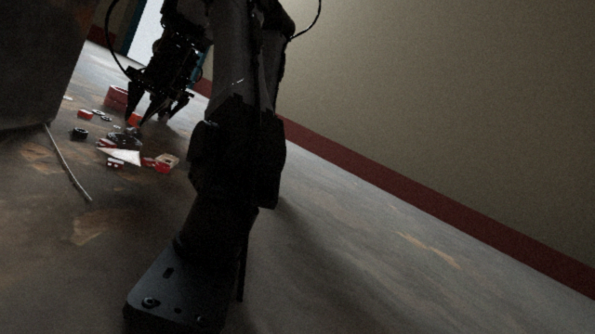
How much greater is the camera distance to the spot at (226, 277) than to the spot at (161, 312)? Answer in centimeters. Tell me briefly.
Estimated 6.7 cm.
How much greater is the camera distance to the spot at (195, 2) than to the spot at (194, 203)? Answer in centimeters. Tell me briefly.
Estimated 24.6 cm.
how far is it the spot at (195, 2) to the spot at (192, 177)
Answer in centimeters. Answer in a sentence.
It comes to 40.6 cm.
Not the pixel distance, the real one: how far is the spot at (226, 277) from the spot at (188, 302)? Answer in centimeters. Tell me briefly.
About 5.1 cm, straight-line.
Work out how far the spot at (194, 203) is from the spot at (161, 312). Answer in centimeters. Tell me briefly.
Estimated: 9.6 cm.
Which one is more in the foreground, the spot at (212, 150) or the spot at (188, 302)? Tell me briefly.
The spot at (188, 302), I think.
